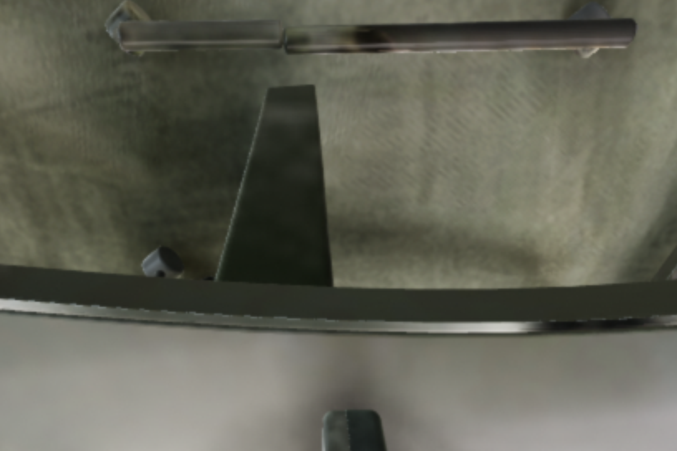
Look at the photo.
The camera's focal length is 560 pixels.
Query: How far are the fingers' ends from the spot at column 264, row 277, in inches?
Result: Estimated at 6.6 inches.
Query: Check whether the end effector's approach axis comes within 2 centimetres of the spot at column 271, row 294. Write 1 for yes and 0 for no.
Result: 0
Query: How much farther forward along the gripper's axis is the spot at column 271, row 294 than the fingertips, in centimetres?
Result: Roughly 1.6 centimetres.
